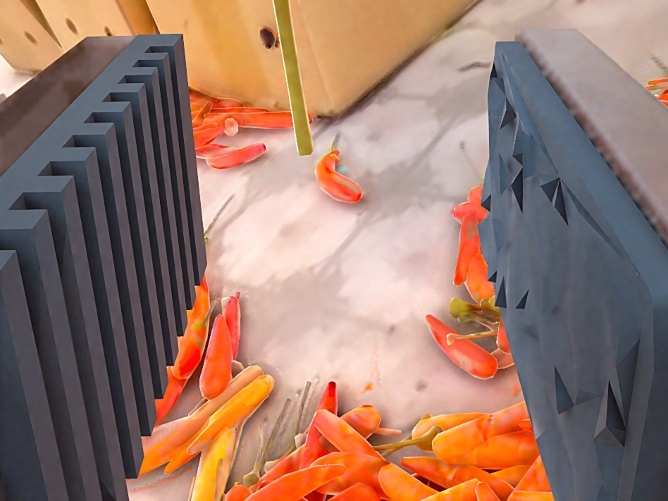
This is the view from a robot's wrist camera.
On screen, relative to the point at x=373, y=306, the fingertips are higher.
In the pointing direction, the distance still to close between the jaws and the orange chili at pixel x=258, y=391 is 7.4 in.
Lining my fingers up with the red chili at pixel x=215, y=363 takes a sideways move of 2.2 in left.
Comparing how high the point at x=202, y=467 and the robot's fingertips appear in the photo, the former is lower.
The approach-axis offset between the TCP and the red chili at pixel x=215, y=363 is 7.9 in.
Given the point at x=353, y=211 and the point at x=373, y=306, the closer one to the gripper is the point at x=373, y=306.
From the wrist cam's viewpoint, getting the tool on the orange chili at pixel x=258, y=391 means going down.
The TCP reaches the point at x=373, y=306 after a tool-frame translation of 0.4 in right, 6.8 in down and 8.9 in forward.
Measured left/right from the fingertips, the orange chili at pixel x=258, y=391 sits 1.5 in left.
